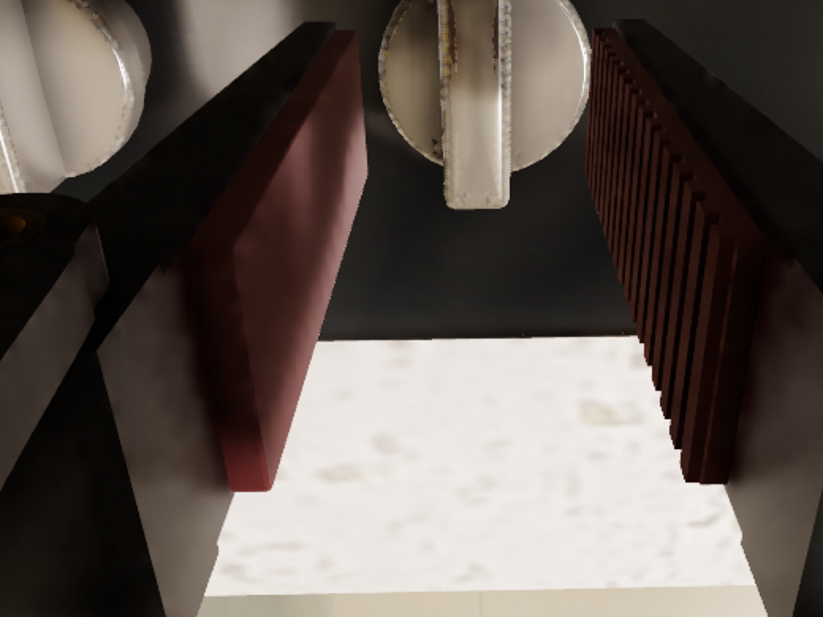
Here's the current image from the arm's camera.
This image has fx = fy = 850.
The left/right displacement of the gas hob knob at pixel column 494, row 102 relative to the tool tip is 0.3 centimetres to the right.
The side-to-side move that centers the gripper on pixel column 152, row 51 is 7.0 centimetres to the left.
